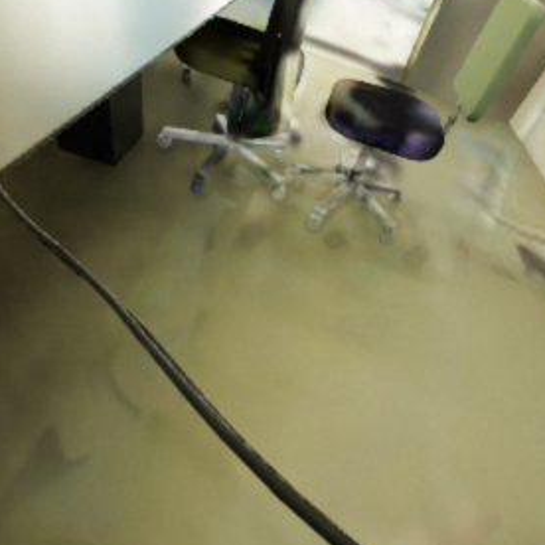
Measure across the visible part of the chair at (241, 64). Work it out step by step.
True size ≈ 44.0 cm
Edges: (174, 53), (302, 75)
Apparent size = √((302 - 174)² + (75 - 53)²) = 130 px
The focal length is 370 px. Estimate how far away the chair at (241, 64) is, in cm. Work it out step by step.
Distance from the camera = focal length · true size / apparent size = 370 · 44.0 / 130 = 125.2 cm
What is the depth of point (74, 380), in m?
0.916
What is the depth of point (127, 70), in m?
0.395
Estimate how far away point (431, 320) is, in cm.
139.1
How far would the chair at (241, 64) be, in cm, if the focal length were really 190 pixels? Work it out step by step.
Distance from the camera = focal length · true size / apparent size = 190 · 44.0 / 130 = 64.3 cm
